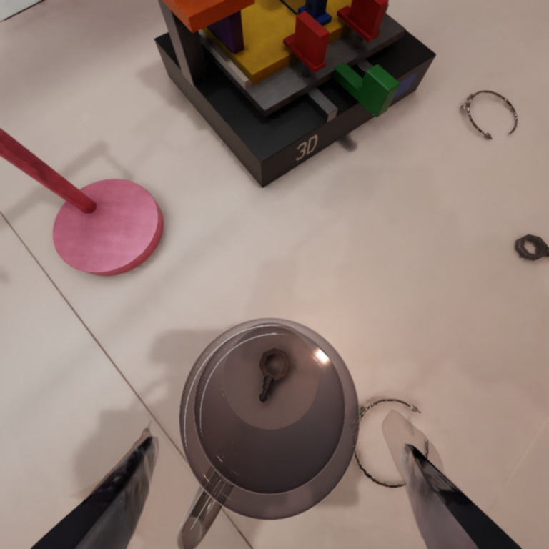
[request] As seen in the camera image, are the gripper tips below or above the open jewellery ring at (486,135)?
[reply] Below
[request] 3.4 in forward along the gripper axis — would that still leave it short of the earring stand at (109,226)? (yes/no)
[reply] Yes
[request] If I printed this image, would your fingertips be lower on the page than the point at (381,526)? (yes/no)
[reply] No
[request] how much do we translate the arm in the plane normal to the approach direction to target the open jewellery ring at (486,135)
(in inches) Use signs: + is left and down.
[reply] (-8.0, -5.7)
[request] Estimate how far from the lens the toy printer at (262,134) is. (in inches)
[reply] 7.6
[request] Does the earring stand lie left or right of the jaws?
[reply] left
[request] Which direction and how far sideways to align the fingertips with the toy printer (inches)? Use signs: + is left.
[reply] 0.4
